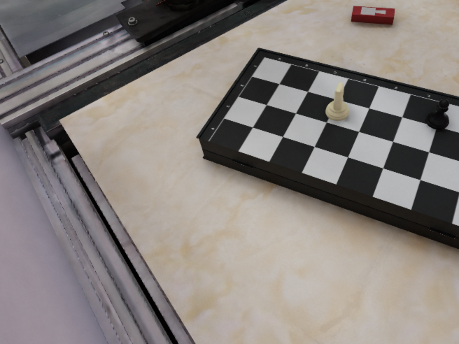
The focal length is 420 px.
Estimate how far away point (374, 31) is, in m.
0.595
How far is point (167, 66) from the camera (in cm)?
59.2
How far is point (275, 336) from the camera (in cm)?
37.0
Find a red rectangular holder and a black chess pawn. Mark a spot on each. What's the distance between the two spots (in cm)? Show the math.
Red rectangular holder: at (370, 12), depth: about 60.0 cm
Black chess pawn: at (439, 124), depth: about 43.2 cm
Offset across the image: about 17.5 cm
Depth offset = 60.0 - 43.2 = 16.8 cm
Distance = sqrt(offset across the image^2 + depth offset^2) = sqrt(17.5^2 + 16.8^2) = 24.3 cm
